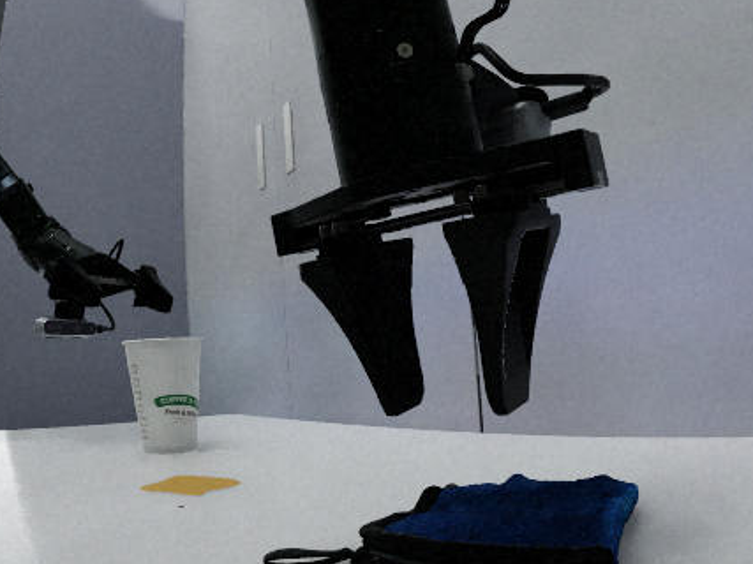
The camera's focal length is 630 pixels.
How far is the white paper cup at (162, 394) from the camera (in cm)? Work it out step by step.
Actual size ≈ 11.8 cm
Opposite edges: (162, 338), (162, 454)
Size in pixels = 454 - 338 = 116 px
Depth = focal length × actual size / size in pixels = 630 × 11.8 / 116 = 64.1 cm
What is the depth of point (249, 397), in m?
1.094
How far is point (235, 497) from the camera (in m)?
0.385
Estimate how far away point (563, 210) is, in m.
0.546
